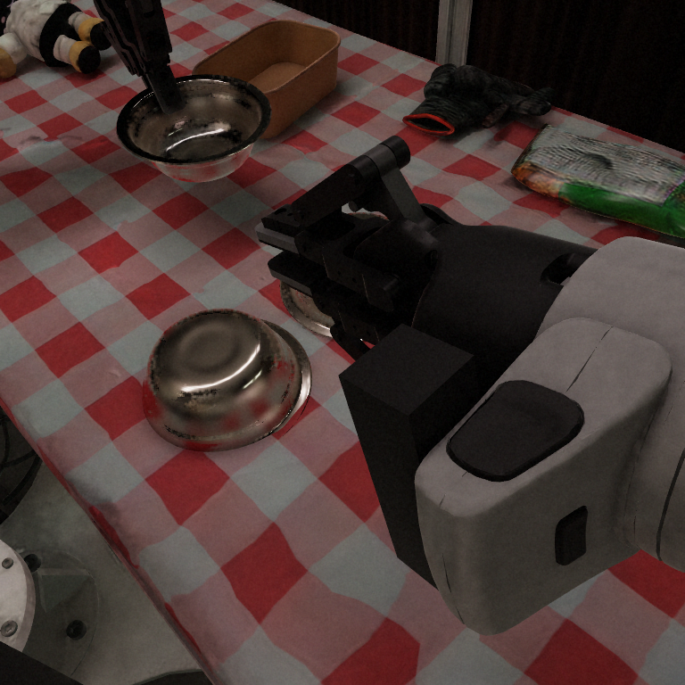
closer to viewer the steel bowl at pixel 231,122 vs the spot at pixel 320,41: The steel bowl at pixel 231,122.
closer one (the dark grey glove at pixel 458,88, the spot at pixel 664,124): The dark grey glove at pixel 458,88.
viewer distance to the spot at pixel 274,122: 64 centimetres.
